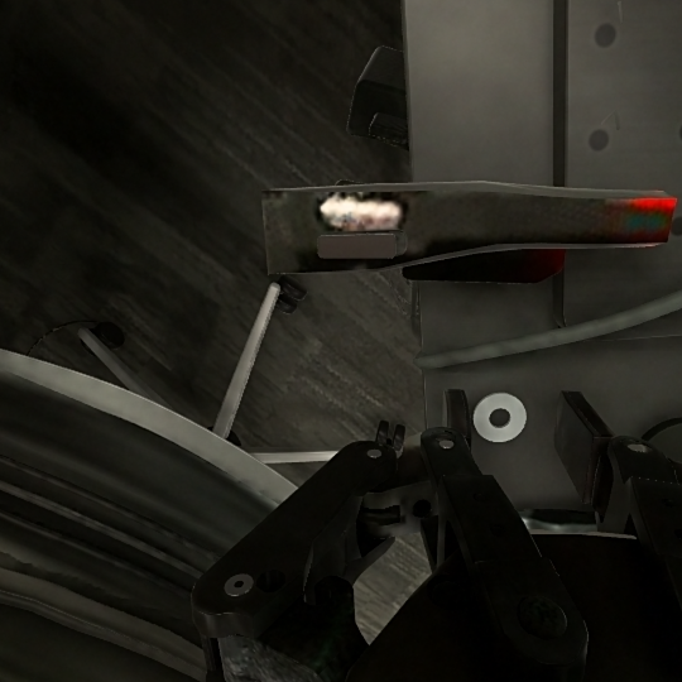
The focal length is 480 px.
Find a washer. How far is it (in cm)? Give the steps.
Pixel: (507, 399)
Edge pixels: (473, 417), (526, 417)
Span in pixels = 526 - 473 = 53 px
True span: about 1.9 cm
Depth = focal length * true span / span in pixels = 480 * 1.9 / 53 = 17.2 cm
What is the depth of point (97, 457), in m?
0.434
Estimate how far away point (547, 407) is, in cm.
17.7
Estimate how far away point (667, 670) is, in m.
0.069
